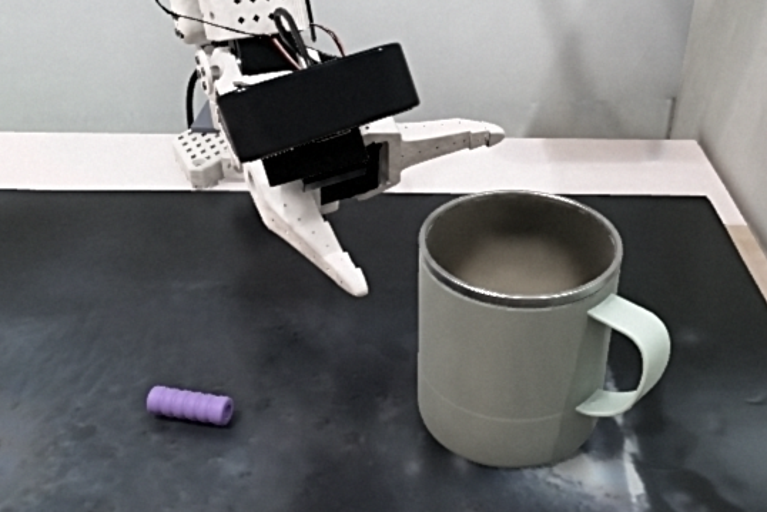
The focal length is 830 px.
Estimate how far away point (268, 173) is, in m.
0.37
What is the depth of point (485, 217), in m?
0.39
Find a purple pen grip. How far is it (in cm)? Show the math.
Location: (204, 404)
Endpoints: (147, 398), (232, 412)
Apparent size = sqrt((232 - 147)^2 + (412 - 398)^2) = 86 px
True size: about 3.8 cm
Distance from the camera = focal length * true size / apparent size = 830 * 3.8 / 86 = 36.7 cm
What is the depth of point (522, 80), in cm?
71.3
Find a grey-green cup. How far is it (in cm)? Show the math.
Location: (526, 278)
Endpoints: (543, 192), (543, 464)
Apparent size = 464 - 192 = 272 px
True size: about 12.4 cm
Distance from the camera = focal length * true size / apparent size = 830 * 12.4 / 272 = 37.8 cm
